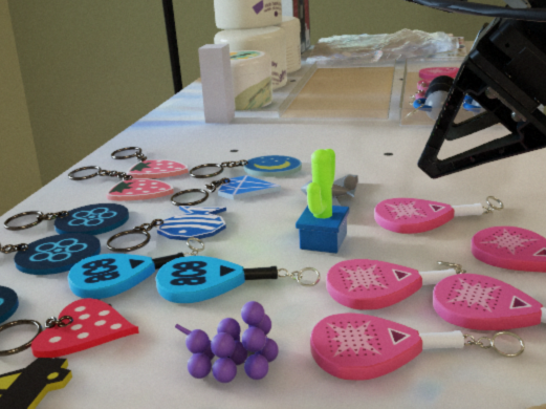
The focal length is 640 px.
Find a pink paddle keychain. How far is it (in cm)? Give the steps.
Pixel: (413, 213)
Opposite edges: (374, 216), (482, 214)
Size in the image = sqrt((482 - 374)^2 + (216 - 214)^2) = 108 px
Physical size ≈ 7.2 cm
Depth = focal length * physical size / size in the image = 640 * 7.2 / 108 = 42.7 cm
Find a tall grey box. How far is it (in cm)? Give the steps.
Pixel: (214, 74)
Opposite edges: (213, 44), (220, 122)
Size in the image = sqrt((220 - 213)^2 + (122 - 44)^2) = 78 px
Physical size ≈ 8.2 cm
Depth = focal length * physical size / size in the image = 640 * 8.2 / 78 = 67.3 cm
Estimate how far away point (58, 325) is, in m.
0.331
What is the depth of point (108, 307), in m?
0.345
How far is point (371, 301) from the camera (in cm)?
32.7
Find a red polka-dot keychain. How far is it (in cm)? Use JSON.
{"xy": [73, 320], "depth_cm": 33.6}
